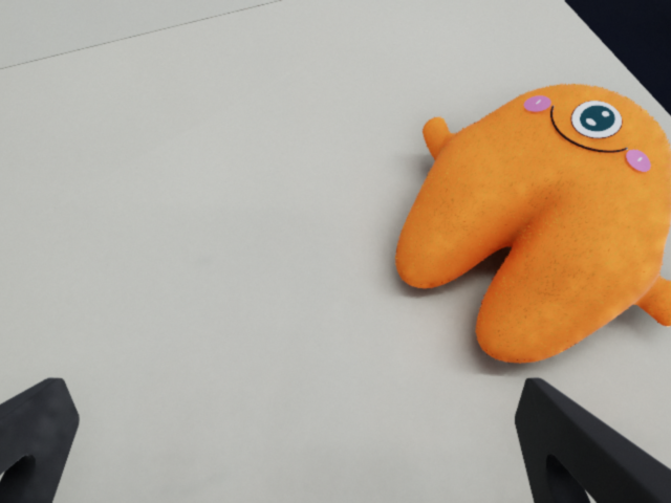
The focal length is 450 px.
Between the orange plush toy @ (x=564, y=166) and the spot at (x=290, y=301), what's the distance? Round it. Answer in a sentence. The spot at (x=290, y=301) lies at a distance from the orange plush toy @ (x=564, y=166) of about 4 in.
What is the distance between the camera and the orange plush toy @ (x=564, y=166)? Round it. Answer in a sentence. The orange plush toy @ (x=564, y=166) lies at roughly 6 in from the camera.
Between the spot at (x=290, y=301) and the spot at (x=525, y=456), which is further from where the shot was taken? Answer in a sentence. Looking at the spot at (x=525, y=456) and the spot at (x=290, y=301), the one further back is the spot at (x=290, y=301).
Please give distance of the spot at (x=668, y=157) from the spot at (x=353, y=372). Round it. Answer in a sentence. The distance of the spot at (x=668, y=157) from the spot at (x=353, y=372) is about 5 in.
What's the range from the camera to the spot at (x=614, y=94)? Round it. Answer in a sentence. The z-distance from the camera to the spot at (x=614, y=94) is 7 in.
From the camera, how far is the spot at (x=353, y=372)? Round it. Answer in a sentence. The estimated depth of the spot at (x=353, y=372) from the camera is 6 in.
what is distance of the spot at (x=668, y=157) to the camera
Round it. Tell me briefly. The depth at the spot at (x=668, y=157) is 6 in.
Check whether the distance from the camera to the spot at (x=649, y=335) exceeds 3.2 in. Yes.
